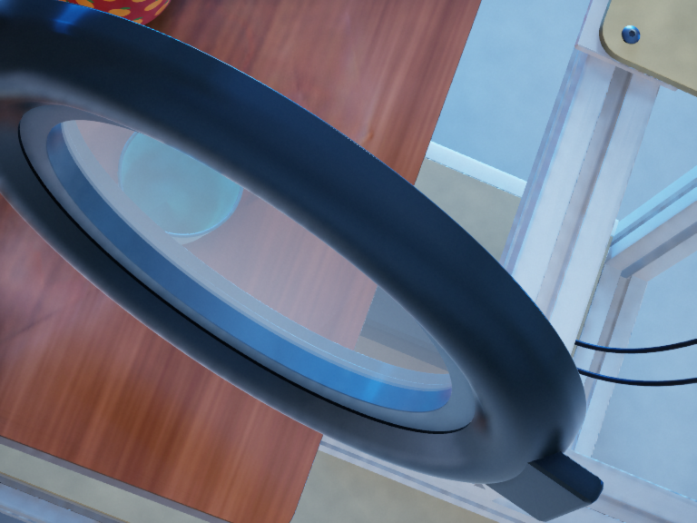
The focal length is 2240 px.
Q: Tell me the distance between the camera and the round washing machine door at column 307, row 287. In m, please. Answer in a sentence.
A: The depth is 0.789 metres.
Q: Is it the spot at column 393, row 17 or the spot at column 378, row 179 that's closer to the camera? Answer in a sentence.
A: That's the spot at column 378, row 179.
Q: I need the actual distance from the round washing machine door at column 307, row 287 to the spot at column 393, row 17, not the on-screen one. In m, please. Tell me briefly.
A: Around 0.294 metres.
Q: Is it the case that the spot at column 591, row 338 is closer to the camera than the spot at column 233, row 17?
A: No
